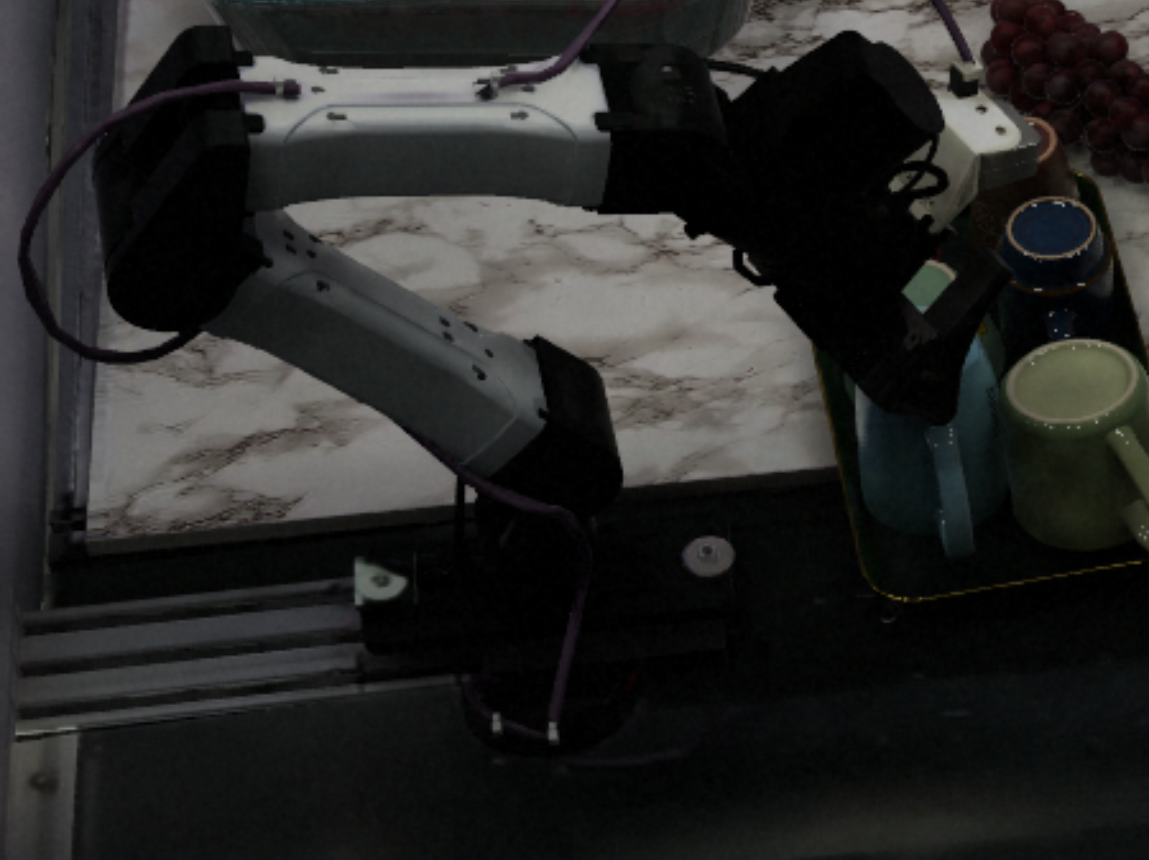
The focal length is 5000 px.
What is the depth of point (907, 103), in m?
2.50
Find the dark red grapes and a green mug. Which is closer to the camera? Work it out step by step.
Dark red grapes: pixel (1050, 34), depth: about 296.6 cm
Green mug: pixel (1088, 498), depth: about 268.3 cm
Compare the depths: 268.3 < 296.6
Answer: green mug
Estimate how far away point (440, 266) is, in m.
2.91
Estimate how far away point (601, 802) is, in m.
2.62
